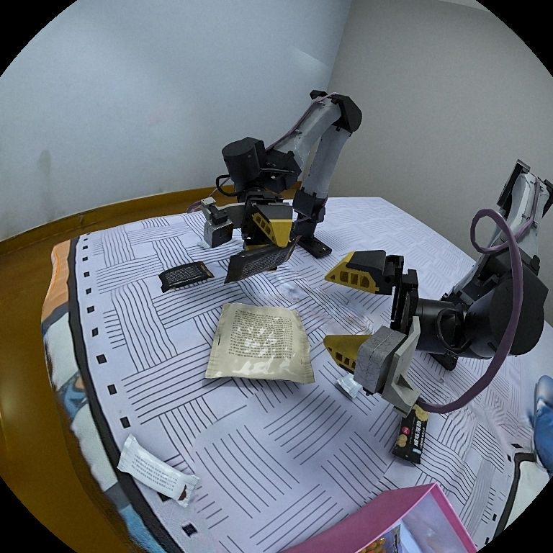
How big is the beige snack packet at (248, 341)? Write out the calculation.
Actual size ≈ 15.5 cm
Edges: (213, 339), (310, 345)
Size in the image = √((310 − 213)² + (345 − 339)²) = 97 px
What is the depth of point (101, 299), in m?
0.359
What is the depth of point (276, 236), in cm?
31.6
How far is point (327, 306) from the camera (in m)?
0.500
